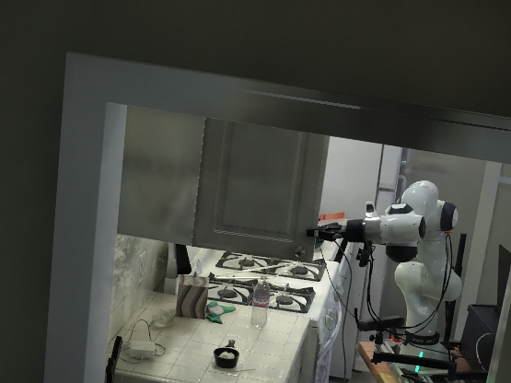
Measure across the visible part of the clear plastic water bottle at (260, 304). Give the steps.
Real span ≈ 19.9 cm
Opposite edges: (258, 328), (263, 275)
Span in pixels = sqrt((263 - 258)^2 + (328 - 275)^2) = 53 px
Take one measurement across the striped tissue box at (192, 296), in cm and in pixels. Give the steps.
Real span ≈ 10.8 cm
Opposite edges: (177, 295), (207, 298)
Span in pixels = sqrt((207 - 177)^2 + (298 - 295)^2) = 30 px
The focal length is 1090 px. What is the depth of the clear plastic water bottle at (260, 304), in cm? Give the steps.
Distance from the camera = focal length * real span / span in pixels = 1090 * 19.9 / 53 = 409.3 cm
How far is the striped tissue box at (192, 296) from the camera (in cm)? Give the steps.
Distance from the camera = focal length * real span / span in pixels = 1090 * 10.8 / 30 = 392.4 cm
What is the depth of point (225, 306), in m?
4.165
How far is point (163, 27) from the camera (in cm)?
205.4
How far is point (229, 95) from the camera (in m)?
2.059
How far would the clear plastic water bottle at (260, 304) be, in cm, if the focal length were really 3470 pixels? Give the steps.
Distance from the camera = focal length * real span / span in pixels = 3470 * 19.9 / 53 = 1302.9 cm
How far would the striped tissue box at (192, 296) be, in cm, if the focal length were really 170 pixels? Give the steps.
Distance from the camera = focal length * real span / span in pixels = 170 * 10.8 / 30 = 61.2 cm
